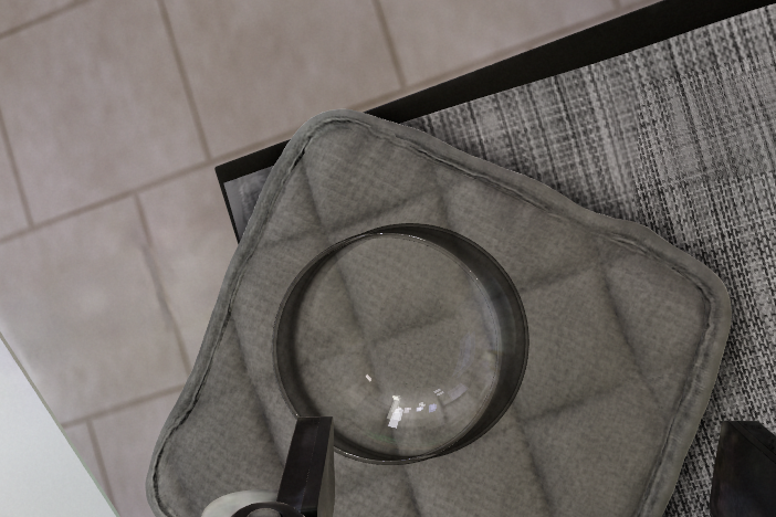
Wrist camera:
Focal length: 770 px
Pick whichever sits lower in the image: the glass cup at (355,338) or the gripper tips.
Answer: the gripper tips
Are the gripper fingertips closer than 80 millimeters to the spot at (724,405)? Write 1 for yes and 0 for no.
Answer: 0
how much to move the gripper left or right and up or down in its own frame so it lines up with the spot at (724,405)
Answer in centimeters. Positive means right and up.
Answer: (11.8, -5.5)
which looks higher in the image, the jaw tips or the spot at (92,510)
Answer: the jaw tips
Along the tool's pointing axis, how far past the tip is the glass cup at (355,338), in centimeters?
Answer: 15.7
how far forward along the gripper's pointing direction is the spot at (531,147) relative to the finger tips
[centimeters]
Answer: 18.9
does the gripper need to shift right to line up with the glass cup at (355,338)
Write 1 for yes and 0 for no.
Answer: 0
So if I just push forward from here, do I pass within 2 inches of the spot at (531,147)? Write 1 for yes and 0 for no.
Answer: 0
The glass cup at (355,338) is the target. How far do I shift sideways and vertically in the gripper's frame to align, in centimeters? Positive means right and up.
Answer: (-3.6, -3.0)
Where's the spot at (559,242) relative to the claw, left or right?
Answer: right
